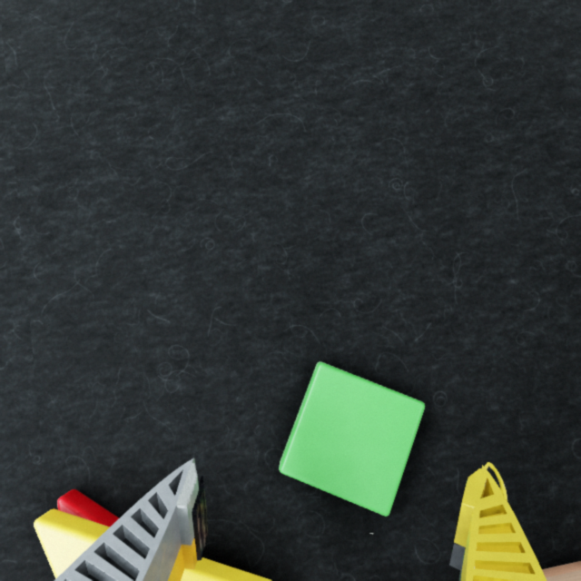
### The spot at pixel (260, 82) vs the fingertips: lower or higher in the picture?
higher

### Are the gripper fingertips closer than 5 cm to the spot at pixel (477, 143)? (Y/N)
N

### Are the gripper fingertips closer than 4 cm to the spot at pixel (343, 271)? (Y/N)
N

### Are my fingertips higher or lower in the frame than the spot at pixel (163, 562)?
higher

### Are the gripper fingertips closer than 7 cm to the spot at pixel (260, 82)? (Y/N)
N

